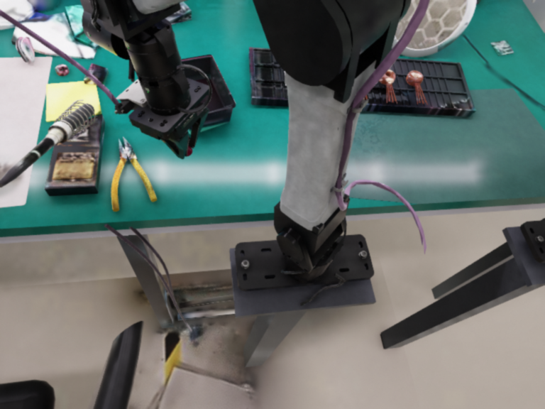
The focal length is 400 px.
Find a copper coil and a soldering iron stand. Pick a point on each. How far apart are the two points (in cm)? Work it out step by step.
Copper coil: at (389, 77), depth ≈ 80.7 cm
Soldering iron stand: at (81, 142), depth ≈ 65.7 cm
Offset across the image ≈ 57.0 cm
Depth offset = 80.7 − 65.7 = 15.0 cm
Straight-line distance = √(offset across the image² + depth offset²) = √(57.0² + 15.0²) = 58.9 cm
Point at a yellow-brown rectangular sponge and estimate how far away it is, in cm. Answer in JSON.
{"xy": [62, 166], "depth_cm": 62.7}
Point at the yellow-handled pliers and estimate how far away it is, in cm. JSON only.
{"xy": [133, 160], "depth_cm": 66.7}
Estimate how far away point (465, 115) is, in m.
0.83
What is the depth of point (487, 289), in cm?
85.9
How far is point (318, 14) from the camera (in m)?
0.24
